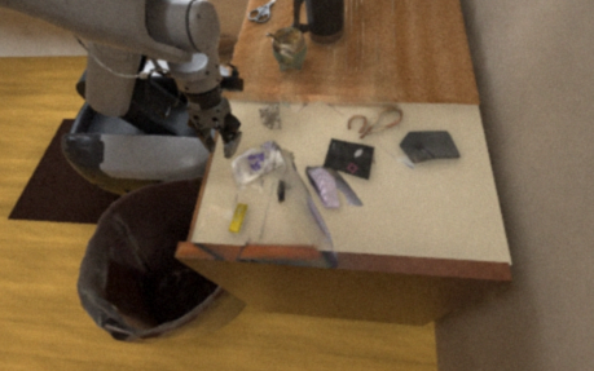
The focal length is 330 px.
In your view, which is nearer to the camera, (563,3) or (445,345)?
(563,3)

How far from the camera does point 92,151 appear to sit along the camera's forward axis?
1.299 metres

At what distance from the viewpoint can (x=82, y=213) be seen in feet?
5.239

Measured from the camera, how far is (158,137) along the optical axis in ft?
4.196

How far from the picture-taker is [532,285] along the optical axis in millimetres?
555

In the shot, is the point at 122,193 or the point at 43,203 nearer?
the point at 122,193

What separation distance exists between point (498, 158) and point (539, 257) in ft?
0.802

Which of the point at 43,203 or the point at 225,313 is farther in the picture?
the point at 43,203

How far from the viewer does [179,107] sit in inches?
56.96

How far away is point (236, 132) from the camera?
0.632 metres

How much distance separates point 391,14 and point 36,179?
72.03 inches

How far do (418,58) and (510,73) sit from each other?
21.5 cm

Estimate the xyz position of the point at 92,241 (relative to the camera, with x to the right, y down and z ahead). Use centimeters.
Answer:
(-67.1, 18.2, 112.4)

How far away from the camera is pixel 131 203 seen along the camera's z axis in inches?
47.71

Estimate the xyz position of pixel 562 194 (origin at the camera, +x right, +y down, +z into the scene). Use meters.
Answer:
(0.396, 0.013, 0.482)

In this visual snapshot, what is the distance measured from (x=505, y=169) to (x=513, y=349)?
13.62 inches

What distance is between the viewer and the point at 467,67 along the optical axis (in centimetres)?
77.0

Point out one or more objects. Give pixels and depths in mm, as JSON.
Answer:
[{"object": "black thermos flask", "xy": [322, 7], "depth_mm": 768}, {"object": "yellow rectangular block", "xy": [242, 211], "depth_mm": 663}, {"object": "white purple tissue pack", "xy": [271, 160], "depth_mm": 717}, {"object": "dark grey slab", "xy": [438, 144], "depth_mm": 676}, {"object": "black packet", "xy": [350, 155], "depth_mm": 697}]
